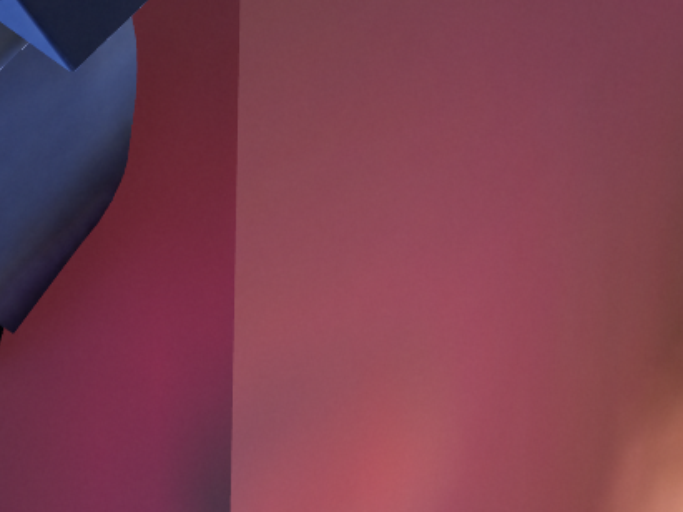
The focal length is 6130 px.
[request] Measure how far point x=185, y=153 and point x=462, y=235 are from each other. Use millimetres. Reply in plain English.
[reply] ~31 millimetres
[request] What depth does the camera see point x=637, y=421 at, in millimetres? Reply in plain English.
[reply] That's 550 millimetres.
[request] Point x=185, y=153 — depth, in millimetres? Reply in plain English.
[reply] Somewhere near 507 millimetres.
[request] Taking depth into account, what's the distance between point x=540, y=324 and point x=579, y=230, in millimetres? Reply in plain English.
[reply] Estimated: 9 millimetres.
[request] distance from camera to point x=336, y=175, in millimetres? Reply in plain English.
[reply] Maybe 512 millimetres.
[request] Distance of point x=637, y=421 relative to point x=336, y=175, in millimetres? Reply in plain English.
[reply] Just about 52 millimetres.
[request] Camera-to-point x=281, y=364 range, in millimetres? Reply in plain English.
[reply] Around 513 millimetres.
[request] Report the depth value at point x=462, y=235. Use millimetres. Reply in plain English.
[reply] Somewhere near 526 millimetres.
